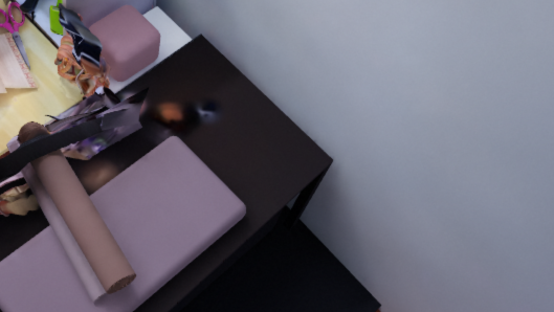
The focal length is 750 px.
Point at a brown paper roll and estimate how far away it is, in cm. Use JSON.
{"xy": [98, 241], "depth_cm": 163.3}
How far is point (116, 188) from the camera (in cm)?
181.4
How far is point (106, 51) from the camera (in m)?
1.971
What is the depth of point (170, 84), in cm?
206.1
